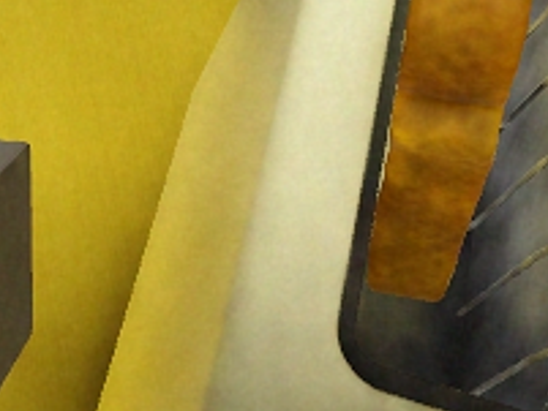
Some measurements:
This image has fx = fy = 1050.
Is point column 533, row 189 less than 30 cm away from where the picture was taken? True or false?
Answer:
True.
How far back from the lens is point column 96, row 379? Answer in centimetres. A rough figure will do.
Answer:
31
From the camera's point of view, is point column 159, row 387 more than 50 cm away? True or false?
Answer:
False.
Is it more than 40 cm from the camera to point column 350, row 77? True or false?
Answer:
False.
Point column 448, row 93 is how far from the camera? Answer in centimetres. A rough figure will do.
Answer:
16
How far away does point column 276, row 115 sit from the point where this was shot? Answer in centimetres. A rough figure will do.
Answer:
18
